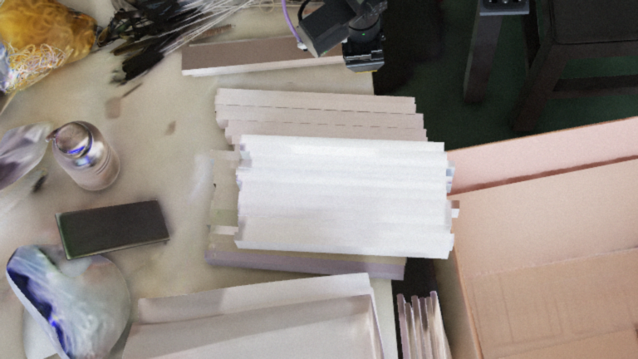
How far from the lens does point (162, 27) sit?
200.7 centimetres

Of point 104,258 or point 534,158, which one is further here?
point 534,158

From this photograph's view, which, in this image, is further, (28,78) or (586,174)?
(586,174)

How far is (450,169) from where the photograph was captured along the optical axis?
72.75 inches

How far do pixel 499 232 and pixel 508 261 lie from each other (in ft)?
0.184

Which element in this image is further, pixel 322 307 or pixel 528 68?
pixel 528 68

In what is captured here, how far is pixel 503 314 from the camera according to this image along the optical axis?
2.212 m

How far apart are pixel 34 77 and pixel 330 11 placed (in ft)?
1.736

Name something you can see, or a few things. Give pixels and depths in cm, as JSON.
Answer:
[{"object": "crumpled plastic bag", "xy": [63, 313], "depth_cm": 181.9}, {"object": "white slab", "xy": [346, 160], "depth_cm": 185.6}]

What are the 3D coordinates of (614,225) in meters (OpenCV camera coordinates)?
(0.540, 0.084, 2.240)

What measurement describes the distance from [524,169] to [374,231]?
515 millimetres

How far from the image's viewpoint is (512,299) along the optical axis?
221.8cm

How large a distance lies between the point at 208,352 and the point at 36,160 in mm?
455

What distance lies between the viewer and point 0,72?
1.938m

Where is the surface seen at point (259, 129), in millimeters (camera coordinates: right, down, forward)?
(-94, -79, 1936)

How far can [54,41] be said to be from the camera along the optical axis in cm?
199.6

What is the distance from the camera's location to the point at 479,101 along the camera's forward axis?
2.697 m

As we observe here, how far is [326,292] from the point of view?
1828mm
